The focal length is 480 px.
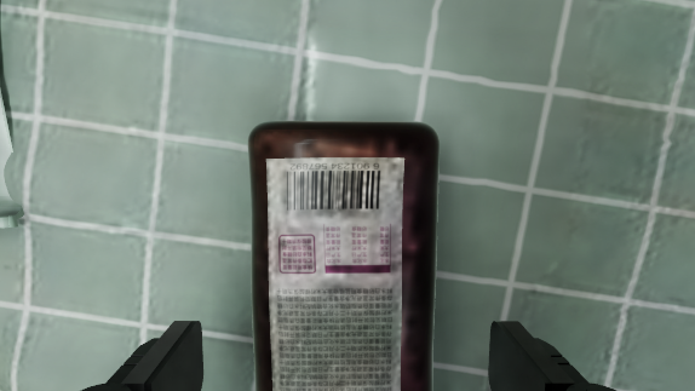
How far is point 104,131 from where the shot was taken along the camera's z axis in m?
0.18

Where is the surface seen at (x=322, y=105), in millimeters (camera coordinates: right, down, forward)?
(-9, -34, 181)

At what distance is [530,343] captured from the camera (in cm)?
12.3

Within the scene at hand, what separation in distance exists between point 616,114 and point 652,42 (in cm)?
2.8

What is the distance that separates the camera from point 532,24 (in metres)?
0.18

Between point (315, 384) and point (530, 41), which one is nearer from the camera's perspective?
point (315, 384)

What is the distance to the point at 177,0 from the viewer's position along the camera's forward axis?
17.4 cm

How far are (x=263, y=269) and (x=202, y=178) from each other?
0.06 metres

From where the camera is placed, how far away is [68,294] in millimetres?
189

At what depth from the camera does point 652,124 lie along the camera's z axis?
7.21 inches

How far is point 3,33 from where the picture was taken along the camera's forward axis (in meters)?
0.17

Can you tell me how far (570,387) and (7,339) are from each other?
204mm

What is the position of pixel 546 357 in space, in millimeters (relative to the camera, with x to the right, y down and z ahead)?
(48, 39, 115)

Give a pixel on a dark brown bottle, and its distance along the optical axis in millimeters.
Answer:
(377, 276), 147 millimeters

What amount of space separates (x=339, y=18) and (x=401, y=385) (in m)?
0.13

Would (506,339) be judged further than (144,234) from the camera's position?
No

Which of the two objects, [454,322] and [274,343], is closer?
[274,343]

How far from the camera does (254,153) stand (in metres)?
0.14
